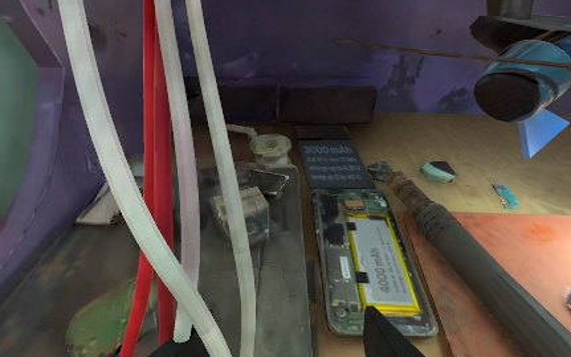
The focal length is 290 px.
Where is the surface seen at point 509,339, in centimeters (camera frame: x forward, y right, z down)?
(20.2, 15.3, 10.8)

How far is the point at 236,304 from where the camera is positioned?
0.651 ft

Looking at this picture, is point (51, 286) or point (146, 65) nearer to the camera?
point (146, 65)

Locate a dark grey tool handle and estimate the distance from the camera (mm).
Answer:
(436,228), 252 mm

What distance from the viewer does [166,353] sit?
0.08 meters

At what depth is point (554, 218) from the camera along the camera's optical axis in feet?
0.95

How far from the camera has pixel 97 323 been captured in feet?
0.62

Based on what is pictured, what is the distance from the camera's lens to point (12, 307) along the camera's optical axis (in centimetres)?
20.1

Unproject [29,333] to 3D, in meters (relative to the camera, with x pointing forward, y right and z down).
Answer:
(0.189, -0.151, 0.091)

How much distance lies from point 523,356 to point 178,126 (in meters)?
0.25

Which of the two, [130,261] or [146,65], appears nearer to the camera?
[146,65]

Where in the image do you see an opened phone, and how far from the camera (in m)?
[366,259], 0.253 m

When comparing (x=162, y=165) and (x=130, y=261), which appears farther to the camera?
(x=130, y=261)

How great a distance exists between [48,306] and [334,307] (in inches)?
7.50

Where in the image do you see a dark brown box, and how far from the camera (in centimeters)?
[317,95], 41.8 centimeters

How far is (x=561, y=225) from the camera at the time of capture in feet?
0.93

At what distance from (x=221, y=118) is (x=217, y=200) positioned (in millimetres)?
189

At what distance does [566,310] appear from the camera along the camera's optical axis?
0.22 metres

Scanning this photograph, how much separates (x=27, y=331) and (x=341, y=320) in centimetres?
19.7

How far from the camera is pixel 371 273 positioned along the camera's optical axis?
9.58 inches
